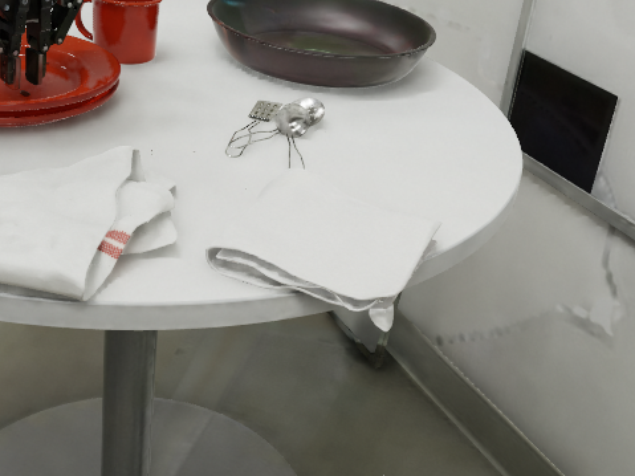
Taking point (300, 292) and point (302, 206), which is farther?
point (302, 206)

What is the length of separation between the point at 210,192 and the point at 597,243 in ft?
2.430

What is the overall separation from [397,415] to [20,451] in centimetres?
68.3

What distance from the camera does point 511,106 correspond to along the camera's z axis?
147.6cm

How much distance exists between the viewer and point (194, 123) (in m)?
0.991

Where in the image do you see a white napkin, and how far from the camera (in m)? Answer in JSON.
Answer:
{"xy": [306, 211], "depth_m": 0.780}

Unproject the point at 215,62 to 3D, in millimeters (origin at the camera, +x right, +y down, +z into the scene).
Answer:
(-134, -230, 1176)

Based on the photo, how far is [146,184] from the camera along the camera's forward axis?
77.0 cm

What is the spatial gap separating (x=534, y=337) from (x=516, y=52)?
477 millimetres

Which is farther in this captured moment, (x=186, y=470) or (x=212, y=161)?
(x=186, y=470)

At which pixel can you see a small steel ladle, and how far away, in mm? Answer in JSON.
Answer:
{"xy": [288, 123], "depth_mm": 998}

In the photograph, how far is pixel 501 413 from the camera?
1634 millimetres

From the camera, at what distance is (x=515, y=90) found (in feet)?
4.800

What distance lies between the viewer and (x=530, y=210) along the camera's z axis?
148.9 centimetres

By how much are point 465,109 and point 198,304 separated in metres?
0.571

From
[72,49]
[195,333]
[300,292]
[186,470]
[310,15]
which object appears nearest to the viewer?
[300,292]

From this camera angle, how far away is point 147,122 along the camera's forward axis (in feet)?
3.210

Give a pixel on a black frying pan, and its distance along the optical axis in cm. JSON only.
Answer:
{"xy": [304, 47], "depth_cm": 127.4}

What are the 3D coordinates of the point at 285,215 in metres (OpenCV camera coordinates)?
(-0.027, -0.019, 0.766)

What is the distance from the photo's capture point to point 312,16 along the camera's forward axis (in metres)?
1.353
